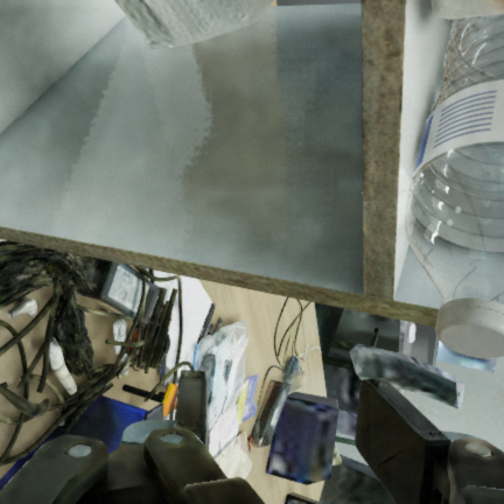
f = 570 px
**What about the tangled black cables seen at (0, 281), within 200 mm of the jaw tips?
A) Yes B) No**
B

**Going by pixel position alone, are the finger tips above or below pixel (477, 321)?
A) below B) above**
A

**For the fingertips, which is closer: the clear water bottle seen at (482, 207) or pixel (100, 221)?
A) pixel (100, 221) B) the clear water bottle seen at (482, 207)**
B

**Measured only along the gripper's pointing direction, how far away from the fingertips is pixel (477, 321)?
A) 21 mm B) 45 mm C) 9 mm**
A

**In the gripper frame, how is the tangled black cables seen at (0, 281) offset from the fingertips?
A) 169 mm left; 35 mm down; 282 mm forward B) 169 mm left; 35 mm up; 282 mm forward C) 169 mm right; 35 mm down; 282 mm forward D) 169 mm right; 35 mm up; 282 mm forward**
A

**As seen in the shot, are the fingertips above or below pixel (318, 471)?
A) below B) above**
B

